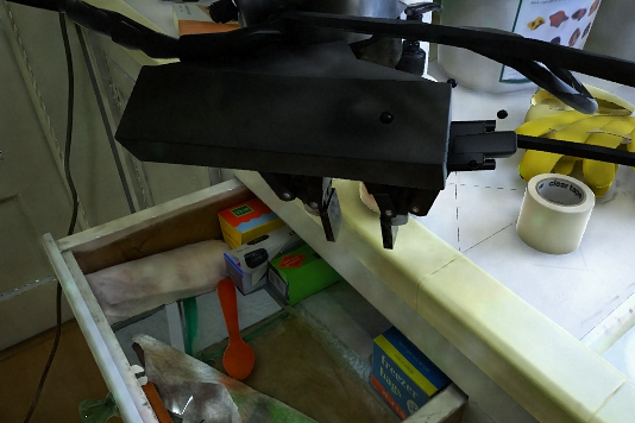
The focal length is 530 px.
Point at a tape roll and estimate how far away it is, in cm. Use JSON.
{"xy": [565, 214], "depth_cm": 43.7}
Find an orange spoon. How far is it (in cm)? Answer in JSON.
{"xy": [243, 357], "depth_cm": 57.7}
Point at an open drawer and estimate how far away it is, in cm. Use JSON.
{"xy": [158, 228], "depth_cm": 66.6}
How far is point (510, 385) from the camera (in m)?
0.384
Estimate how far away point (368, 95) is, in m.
0.198
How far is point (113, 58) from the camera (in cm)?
100.5
